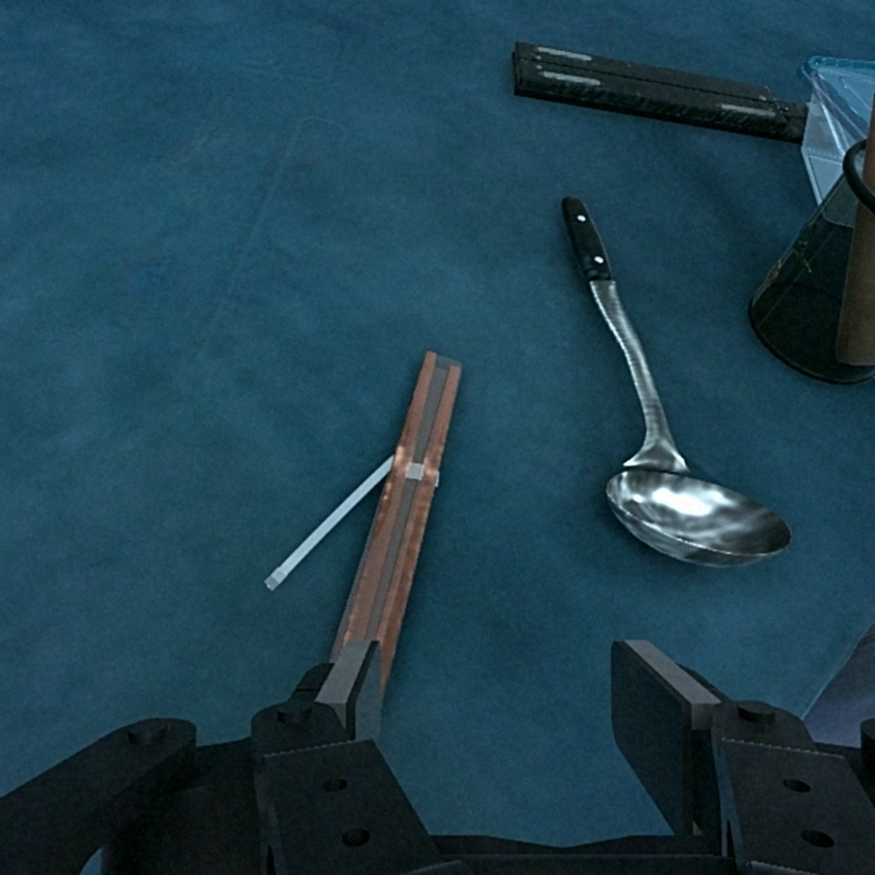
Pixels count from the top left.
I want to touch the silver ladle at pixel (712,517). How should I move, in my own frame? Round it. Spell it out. right: eleven centimetres, up: two centimetres, forward: fifteen centimetres
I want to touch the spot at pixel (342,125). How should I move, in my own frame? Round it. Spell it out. left: eight centimetres, up: twenty-eight centimetres, forward: twenty-eight centimetres
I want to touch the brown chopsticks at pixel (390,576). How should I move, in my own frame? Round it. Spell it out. left: three centimetres, up: zero centimetres, forward: eleven centimetres
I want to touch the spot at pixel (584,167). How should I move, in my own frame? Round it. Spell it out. right: nine centimetres, up: twenty-six centimetres, forward: thirty centimetres
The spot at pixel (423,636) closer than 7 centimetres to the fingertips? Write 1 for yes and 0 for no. 0
